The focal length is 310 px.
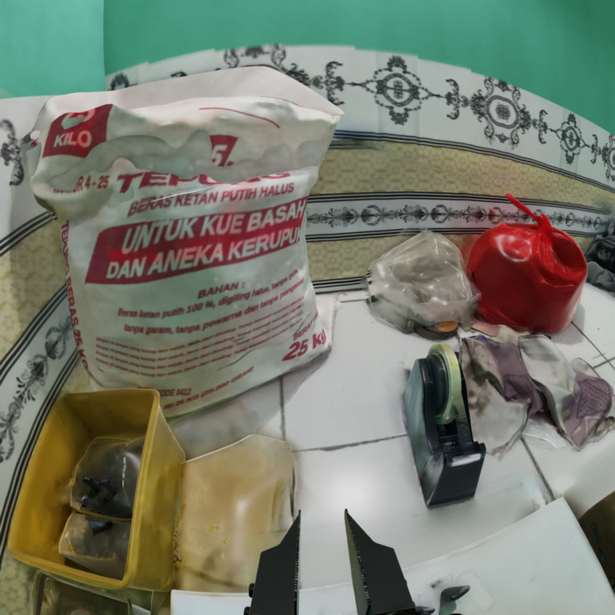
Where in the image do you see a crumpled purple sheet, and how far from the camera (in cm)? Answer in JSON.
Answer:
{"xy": [507, 376], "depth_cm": 38.1}

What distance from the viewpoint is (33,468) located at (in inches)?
7.80

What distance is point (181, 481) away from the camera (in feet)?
0.961

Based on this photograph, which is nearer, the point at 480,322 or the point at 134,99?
the point at 134,99

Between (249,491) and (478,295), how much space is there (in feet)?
1.614

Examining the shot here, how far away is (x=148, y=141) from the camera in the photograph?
210 millimetres

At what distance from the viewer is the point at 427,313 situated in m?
0.507

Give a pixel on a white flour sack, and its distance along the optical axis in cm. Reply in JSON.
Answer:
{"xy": [209, 217], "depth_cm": 24.4}

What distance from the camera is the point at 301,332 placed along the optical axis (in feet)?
1.256

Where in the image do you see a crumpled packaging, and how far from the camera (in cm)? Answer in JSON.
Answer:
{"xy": [580, 399], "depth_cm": 31.9}

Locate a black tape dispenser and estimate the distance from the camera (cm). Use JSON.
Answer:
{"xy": [448, 467], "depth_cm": 24.8}

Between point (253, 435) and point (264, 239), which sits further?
point (253, 435)

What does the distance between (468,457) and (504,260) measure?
0.366m

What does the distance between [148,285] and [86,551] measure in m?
0.283

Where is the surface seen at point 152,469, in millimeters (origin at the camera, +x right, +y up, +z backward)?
(-147, -154, -236)

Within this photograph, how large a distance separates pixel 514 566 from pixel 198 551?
0.894ft

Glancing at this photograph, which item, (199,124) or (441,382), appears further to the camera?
(441,382)

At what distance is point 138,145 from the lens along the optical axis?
0.210 m

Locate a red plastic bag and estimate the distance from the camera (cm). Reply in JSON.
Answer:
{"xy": [537, 300], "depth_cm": 43.8}

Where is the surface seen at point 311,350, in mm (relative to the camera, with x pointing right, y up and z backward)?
(5, -61, -429)

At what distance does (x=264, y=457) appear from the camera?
12.64 inches

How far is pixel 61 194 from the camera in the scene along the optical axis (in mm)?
223
